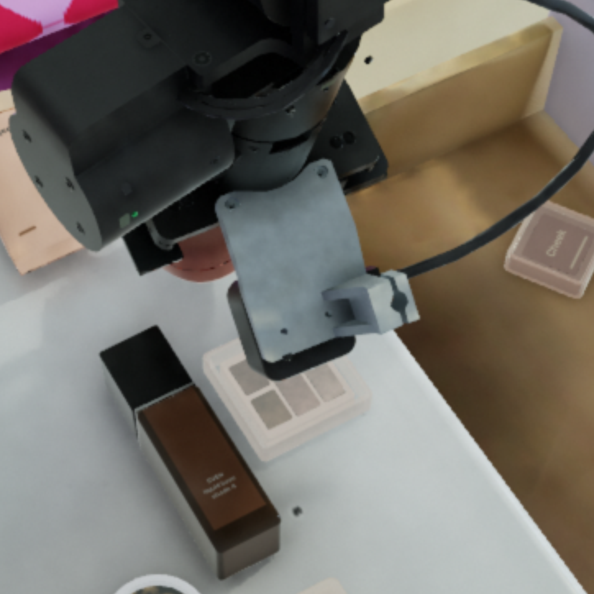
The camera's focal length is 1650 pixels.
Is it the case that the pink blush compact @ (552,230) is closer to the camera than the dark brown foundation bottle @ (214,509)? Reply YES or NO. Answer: NO.
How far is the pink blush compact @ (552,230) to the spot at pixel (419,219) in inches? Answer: ~3.2 inches.
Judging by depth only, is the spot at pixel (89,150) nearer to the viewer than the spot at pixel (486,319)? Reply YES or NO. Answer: YES.
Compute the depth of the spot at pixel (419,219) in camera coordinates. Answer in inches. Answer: ~40.3 inches.
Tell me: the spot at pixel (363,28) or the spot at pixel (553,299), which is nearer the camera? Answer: The spot at pixel (363,28).
